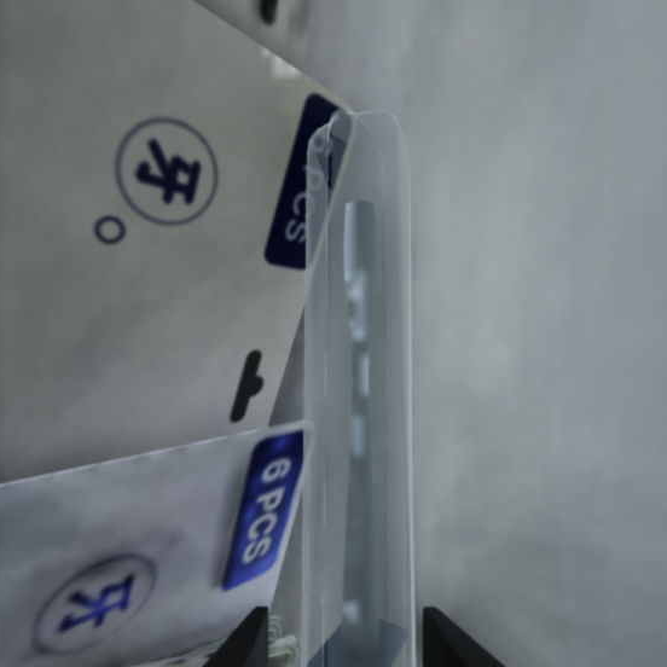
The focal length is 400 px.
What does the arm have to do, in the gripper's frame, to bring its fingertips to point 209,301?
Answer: Go 36 mm left, 74 mm up and 21 mm forward.
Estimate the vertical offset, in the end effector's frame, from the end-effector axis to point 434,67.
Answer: Move the gripper 142 mm up.
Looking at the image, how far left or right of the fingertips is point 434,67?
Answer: Best guess: 27 mm right.
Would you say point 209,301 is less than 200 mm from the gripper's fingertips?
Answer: Yes
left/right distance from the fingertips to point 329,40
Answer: 3 mm left, more or less.
